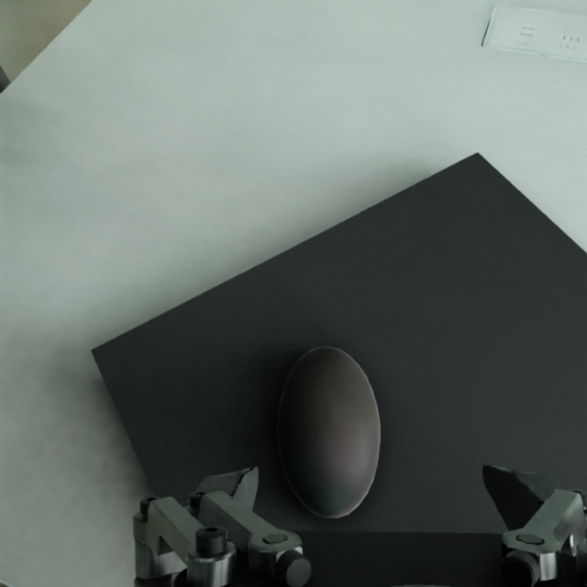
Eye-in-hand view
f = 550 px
Input: Range to the mouse seen at <328, 422>?
Output: 295 millimeters
Input: Please report the distance between the lens and the point at <492, 372>.
Output: 340 millimeters
Input: Can you tell how far the point at <474, 205> is from the camera?
Output: 406 millimeters
Input: Let me know how far beyond the point at <35, 284> the point at <564, 83> sits along the viewing direction.
Output: 83 millimeters
Input: From this vantage point, how far off is the point at <197, 514>?
Output: 149 millimeters
Input: Estimate how far from the lens the point at <481, 503> is.
Output: 303 millimeters
